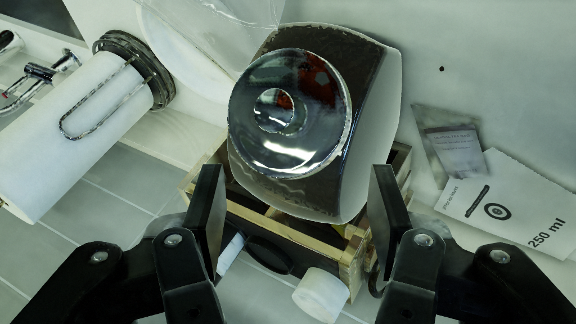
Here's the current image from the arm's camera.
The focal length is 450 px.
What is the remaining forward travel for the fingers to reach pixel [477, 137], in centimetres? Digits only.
32.4
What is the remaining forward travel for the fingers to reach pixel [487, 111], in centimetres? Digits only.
31.9
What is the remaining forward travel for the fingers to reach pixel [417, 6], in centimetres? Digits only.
33.1
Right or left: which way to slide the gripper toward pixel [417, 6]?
right
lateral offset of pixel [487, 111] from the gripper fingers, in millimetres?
right: 223
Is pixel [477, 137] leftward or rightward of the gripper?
right
